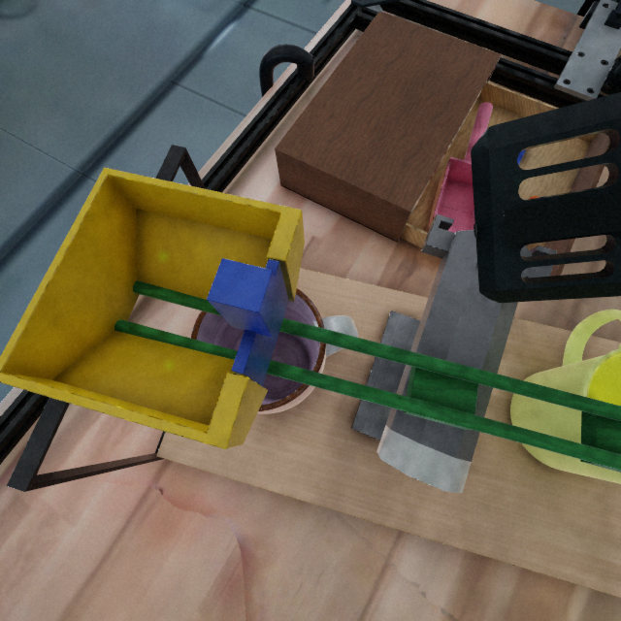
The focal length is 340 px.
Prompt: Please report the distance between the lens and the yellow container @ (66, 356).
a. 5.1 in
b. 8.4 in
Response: a

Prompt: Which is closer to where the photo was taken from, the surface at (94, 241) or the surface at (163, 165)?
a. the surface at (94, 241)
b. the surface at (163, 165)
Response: a

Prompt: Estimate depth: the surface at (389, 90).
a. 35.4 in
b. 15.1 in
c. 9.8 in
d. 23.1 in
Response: b

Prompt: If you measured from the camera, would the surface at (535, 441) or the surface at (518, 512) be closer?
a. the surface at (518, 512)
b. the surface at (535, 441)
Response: b

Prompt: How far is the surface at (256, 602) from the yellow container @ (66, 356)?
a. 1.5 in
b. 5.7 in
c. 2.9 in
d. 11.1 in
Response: d

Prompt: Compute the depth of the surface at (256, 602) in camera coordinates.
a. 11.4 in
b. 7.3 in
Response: a

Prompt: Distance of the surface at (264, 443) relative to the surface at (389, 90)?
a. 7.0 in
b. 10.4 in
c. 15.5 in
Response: c

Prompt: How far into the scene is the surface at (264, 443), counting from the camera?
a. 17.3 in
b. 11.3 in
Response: b

